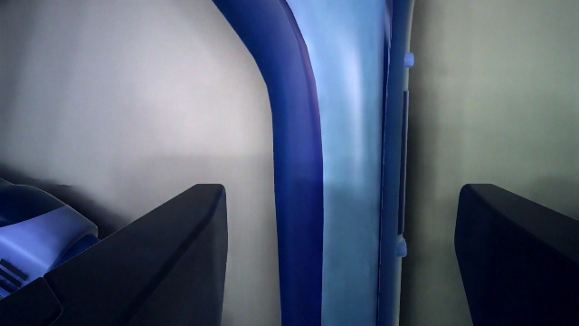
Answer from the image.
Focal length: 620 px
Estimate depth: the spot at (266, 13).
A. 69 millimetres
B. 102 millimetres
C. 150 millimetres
B
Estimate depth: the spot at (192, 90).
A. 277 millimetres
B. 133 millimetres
B
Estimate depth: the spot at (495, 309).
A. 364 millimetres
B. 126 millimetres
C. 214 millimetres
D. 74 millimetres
D
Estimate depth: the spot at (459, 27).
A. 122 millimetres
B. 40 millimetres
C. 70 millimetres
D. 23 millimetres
A
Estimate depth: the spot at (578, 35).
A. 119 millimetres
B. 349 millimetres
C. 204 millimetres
A
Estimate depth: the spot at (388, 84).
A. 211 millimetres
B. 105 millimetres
B
